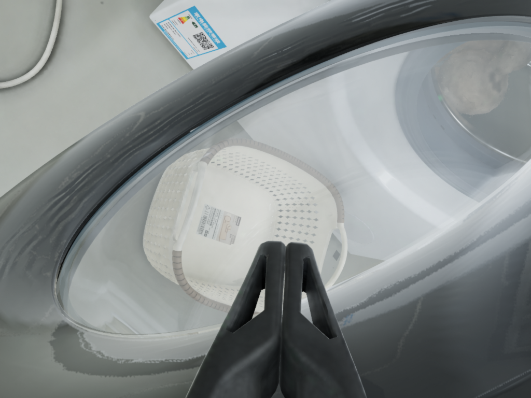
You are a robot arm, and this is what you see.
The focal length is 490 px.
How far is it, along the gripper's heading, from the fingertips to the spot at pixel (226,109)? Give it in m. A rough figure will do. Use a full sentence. For the fingertips to be even with the spot at pixel (226,109), the arm must advance 0.31 m.
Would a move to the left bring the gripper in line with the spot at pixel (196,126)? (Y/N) Y.
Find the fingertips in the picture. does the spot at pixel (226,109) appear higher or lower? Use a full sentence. The spot at pixel (226,109) is higher in the picture.
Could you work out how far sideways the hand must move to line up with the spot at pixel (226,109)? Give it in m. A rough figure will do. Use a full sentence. The sideways correction needed to align the end effector with the spot at pixel (226,109) is 0.06 m left.
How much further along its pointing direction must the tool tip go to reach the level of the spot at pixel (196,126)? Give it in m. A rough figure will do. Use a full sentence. Ignoring sideways offset, the spot at pixel (196,126) is ahead of the fingertips along the gripper's axis by 0.30 m.
